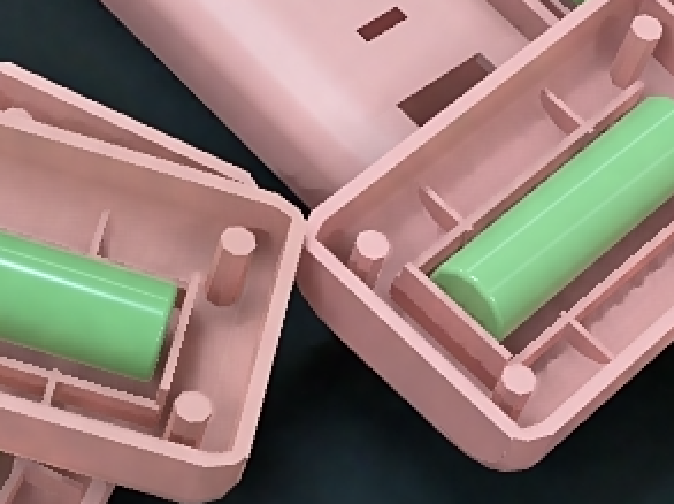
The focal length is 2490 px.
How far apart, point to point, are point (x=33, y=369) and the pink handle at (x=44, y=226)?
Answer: Close to 1.0 in.
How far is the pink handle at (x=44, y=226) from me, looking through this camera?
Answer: The camera is 13.7 in from the pink handle at (x=44, y=226).
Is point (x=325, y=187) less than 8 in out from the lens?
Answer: No.
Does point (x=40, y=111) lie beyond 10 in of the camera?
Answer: Yes.
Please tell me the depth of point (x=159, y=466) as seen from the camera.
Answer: 12.5 in from the camera.
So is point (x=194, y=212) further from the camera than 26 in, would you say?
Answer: No.
